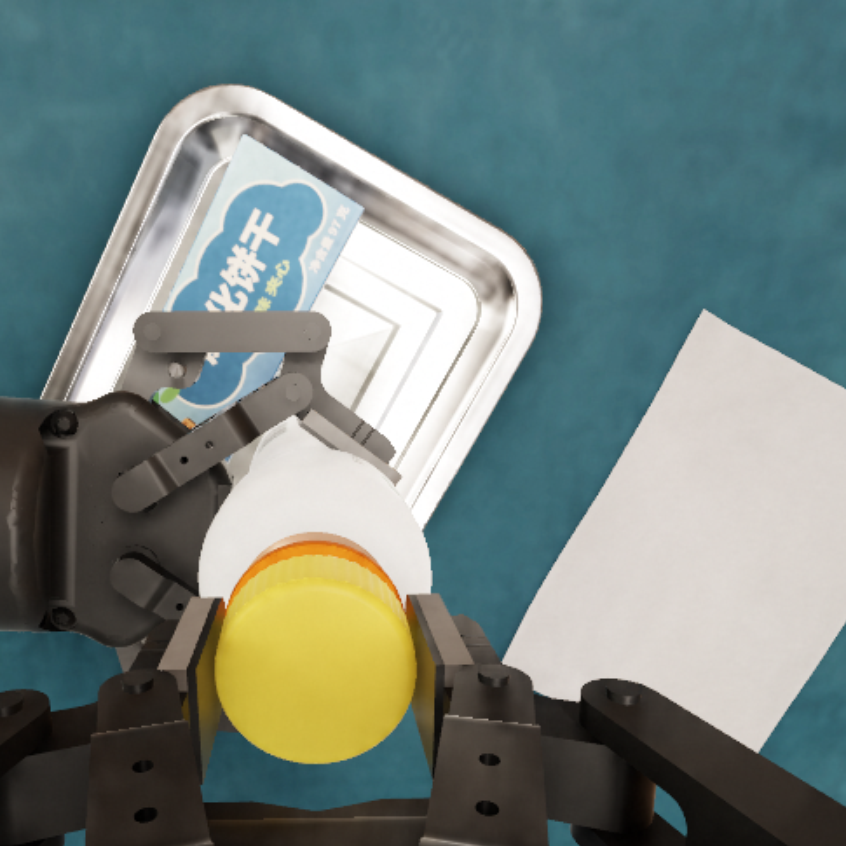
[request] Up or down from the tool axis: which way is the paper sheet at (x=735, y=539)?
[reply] In the end effector's frame, the vertical direction toward the paper sheet at (x=735, y=539) is down.
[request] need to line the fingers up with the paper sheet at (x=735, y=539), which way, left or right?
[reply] Right, that's it.
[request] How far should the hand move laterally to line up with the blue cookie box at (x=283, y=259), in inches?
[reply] For the blue cookie box at (x=283, y=259): 0.5 inches to the left.
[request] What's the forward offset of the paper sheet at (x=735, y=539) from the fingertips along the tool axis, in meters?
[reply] 0.215 meters along the approach axis.
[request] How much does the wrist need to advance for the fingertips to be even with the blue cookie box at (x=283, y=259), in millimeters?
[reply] 168 millimeters more.
